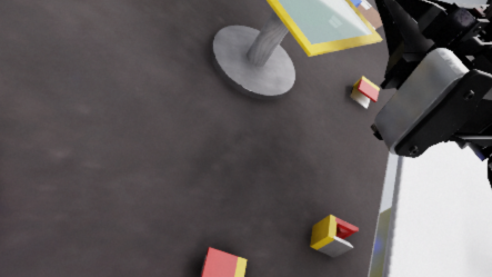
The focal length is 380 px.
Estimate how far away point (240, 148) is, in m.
0.332
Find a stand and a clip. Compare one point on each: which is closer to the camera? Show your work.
Stand: pixel (261, 57), depth ≈ 38.0 cm
Clip: pixel (327, 243), depth ≈ 29.8 cm
Depths: 29.8 < 38.0
Closer to the camera: clip
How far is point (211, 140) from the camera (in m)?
0.322
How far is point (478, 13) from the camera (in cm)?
24.1
